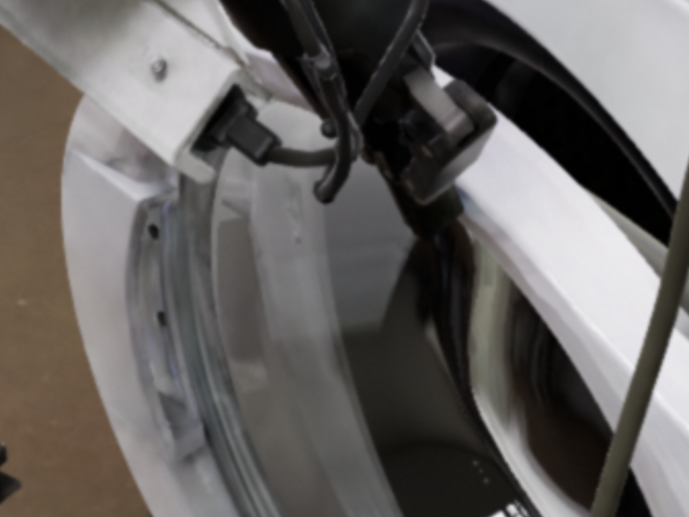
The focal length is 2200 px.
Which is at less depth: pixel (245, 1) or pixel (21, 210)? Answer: pixel (245, 1)
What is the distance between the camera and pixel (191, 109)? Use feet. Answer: 2.3 ft
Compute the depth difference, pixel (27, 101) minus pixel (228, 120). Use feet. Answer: 5.7 ft
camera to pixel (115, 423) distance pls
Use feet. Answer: 4.1 ft
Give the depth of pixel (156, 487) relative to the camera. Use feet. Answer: 4.1 ft
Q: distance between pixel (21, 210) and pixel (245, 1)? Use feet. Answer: 5.1 ft
